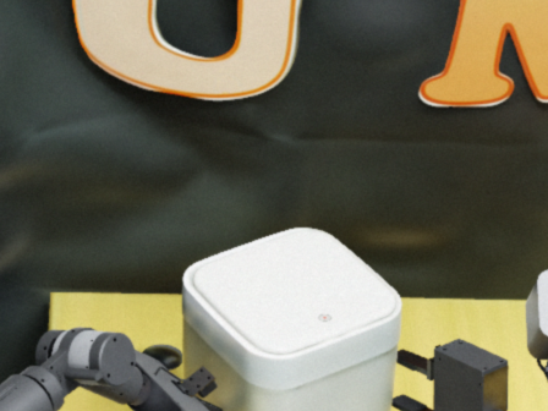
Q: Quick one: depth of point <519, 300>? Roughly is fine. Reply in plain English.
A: The z-distance from the camera to point <519, 300> is 344 centimetres.
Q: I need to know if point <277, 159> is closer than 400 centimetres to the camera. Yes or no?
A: Yes.
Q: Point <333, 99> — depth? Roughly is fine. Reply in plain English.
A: From where the picture was taken, point <333, 99> is about 308 centimetres away.
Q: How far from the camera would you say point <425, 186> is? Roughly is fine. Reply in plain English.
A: The range from the camera to point <425, 186> is 323 centimetres.
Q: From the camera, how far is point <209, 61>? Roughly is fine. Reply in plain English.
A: In camera coordinates, point <209, 61> has a depth of 304 centimetres.
